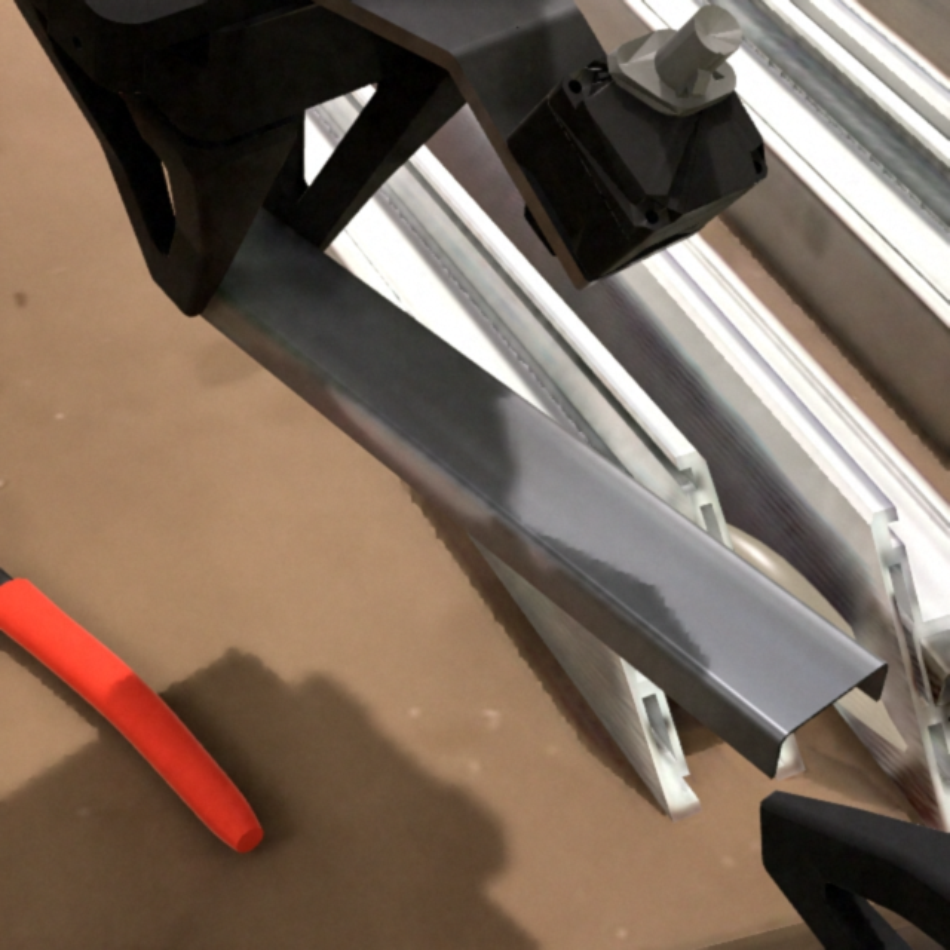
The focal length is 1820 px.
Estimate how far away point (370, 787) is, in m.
0.40
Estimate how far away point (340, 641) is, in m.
0.43
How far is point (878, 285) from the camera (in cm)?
50.5
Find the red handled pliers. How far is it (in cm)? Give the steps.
Location: (118, 705)
Opposite edges: (111, 724), (148, 685)
Size in pixels = sqrt((148 - 111)^2 + (724 - 685)^2) = 54 px
Actual size: about 1.1 cm
Depth = focal length * actual size / size in pixels = 1820 * 1.1 / 54 = 37.1 cm
